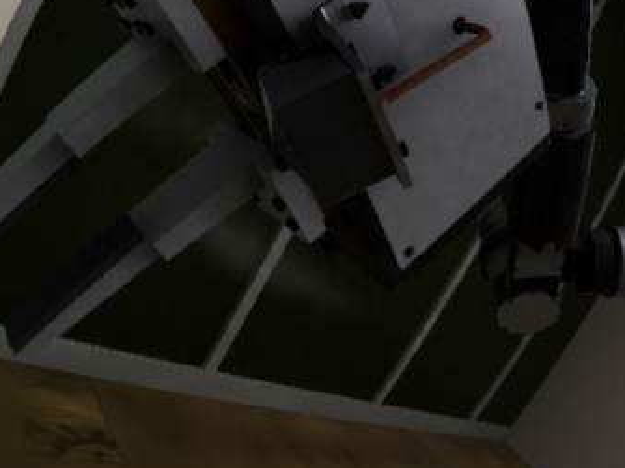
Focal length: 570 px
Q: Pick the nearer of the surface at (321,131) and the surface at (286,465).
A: the surface at (321,131)
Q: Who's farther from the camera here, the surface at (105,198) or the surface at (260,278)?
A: the surface at (260,278)
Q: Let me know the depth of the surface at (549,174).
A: 12.9 inches
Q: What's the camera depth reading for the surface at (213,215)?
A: 5.5 inches
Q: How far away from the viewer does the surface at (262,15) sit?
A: 4.5 inches
